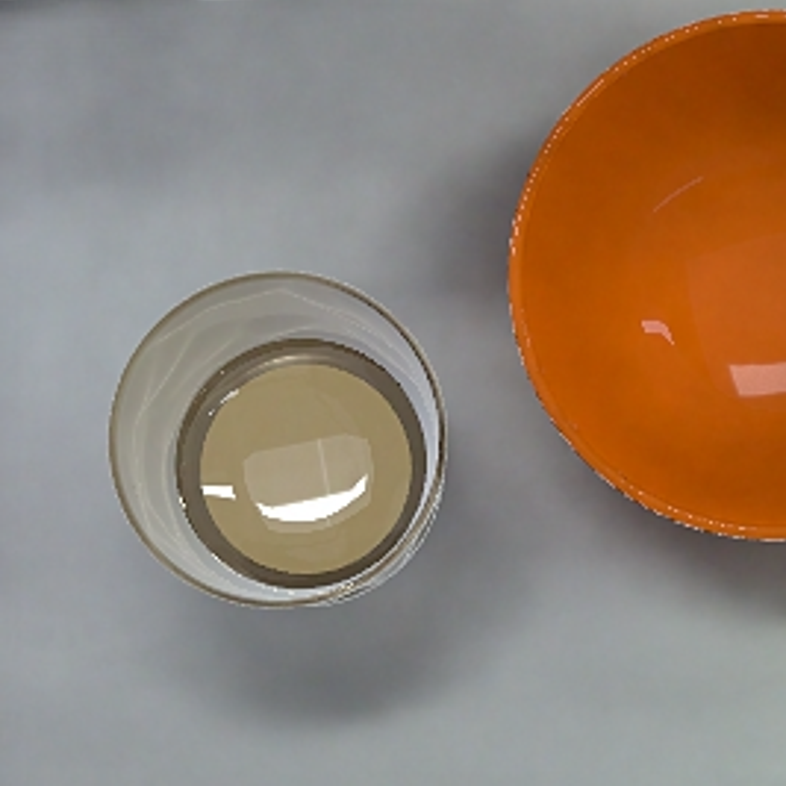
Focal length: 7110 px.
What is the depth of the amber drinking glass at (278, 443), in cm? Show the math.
Actual span ≈ 7.4 cm
Opposite edges: (278, 271), (278, 608)
Apparent span = 608 − 271 = 337 px
Depth = focal length × actual span ÷ apparent span = 7110 × 7.4 ÷ 337 = 156.1 cm
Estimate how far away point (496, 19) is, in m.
1.635
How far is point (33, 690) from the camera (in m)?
1.616
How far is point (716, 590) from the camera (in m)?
1.620
